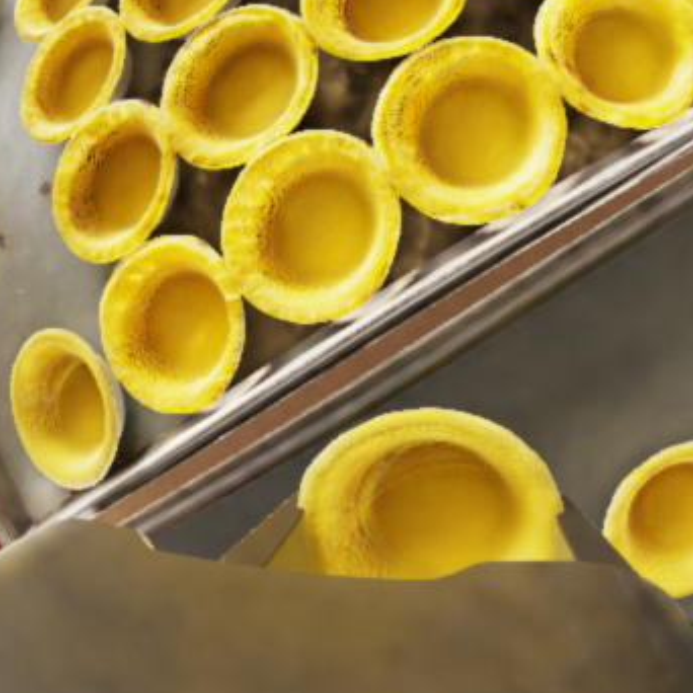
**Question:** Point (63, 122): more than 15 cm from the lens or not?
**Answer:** Yes

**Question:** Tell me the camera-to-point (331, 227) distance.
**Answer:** 18.6 cm

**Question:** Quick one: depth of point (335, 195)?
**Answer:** 18.5 cm

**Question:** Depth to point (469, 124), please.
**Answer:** 17.1 cm

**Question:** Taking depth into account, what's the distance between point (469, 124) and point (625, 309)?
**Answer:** 8.8 cm

